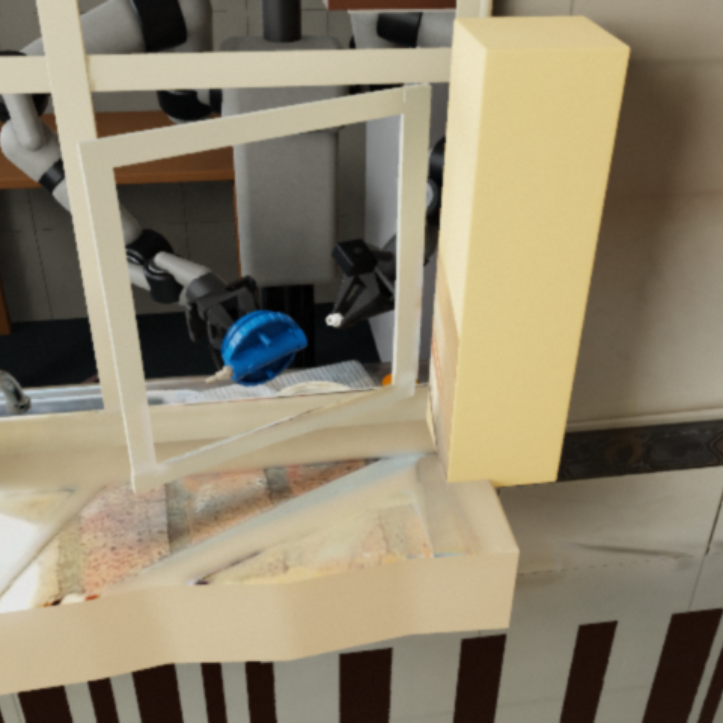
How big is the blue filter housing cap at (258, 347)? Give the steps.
True size ≈ 10.0 cm
Edge pixels: (233, 372), (289, 317)
Size in the image = √((289 - 233)² + (372 - 317)²) = 78 px
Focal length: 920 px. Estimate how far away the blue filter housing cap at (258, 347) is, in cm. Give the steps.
Depth = focal length · true size / size in the image = 920 · 10.0 / 78 = 117.9 cm
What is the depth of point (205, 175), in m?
2.54
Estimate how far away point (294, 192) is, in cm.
151.0
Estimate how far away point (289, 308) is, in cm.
175.7
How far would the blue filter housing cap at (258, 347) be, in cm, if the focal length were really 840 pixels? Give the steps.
Depth = focal length · true size / size in the image = 840 · 10.0 / 78 = 107.7 cm
